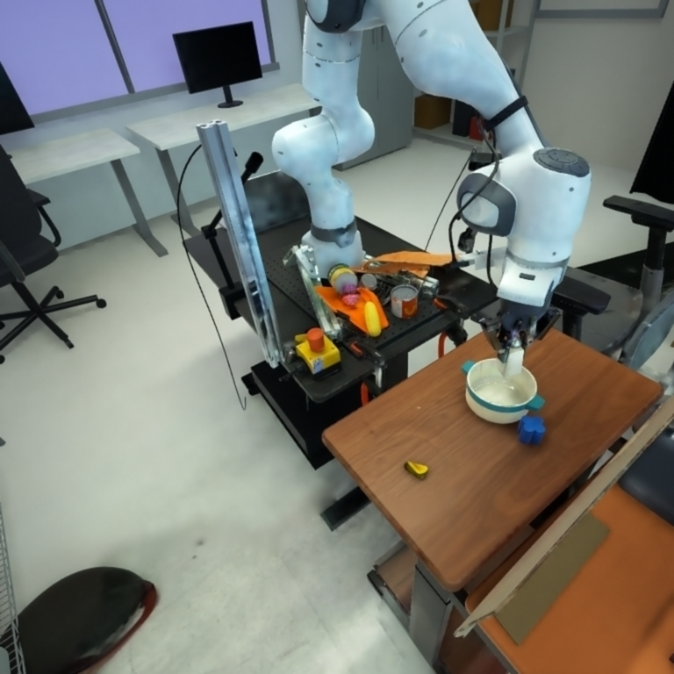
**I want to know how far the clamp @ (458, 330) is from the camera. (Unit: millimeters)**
1037 millimetres

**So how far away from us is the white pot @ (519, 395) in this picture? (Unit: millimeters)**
822 millimetres

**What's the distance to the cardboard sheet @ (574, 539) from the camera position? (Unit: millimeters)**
726 millimetres

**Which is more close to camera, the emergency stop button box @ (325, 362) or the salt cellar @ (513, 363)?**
the salt cellar

